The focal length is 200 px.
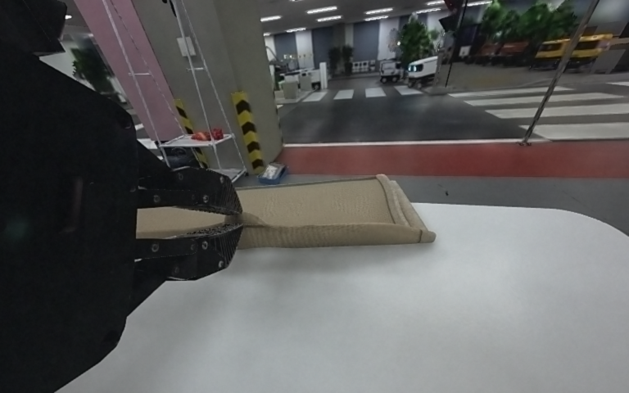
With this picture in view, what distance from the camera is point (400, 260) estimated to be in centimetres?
19.8

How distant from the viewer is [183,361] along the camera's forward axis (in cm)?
14.6

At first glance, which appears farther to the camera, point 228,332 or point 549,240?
point 549,240

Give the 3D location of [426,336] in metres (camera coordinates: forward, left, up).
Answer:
(0.145, -0.080, -0.101)

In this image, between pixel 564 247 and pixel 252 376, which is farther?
pixel 564 247

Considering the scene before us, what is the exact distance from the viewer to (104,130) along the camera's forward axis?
0.061 m

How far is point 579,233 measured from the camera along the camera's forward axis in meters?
0.205

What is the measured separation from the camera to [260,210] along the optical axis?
0.281 metres

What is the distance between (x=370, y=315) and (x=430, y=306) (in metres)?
0.049

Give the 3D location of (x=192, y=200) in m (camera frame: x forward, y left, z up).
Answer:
(0.118, 0.071, -0.002)

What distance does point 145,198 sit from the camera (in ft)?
0.290

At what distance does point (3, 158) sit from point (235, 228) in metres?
0.133

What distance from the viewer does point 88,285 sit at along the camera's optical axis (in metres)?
0.056

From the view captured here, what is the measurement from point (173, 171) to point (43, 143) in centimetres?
5.8

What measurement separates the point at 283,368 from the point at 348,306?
63 millimetres

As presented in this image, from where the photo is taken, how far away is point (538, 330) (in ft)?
0.465

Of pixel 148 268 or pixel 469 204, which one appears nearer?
pixel 148 268
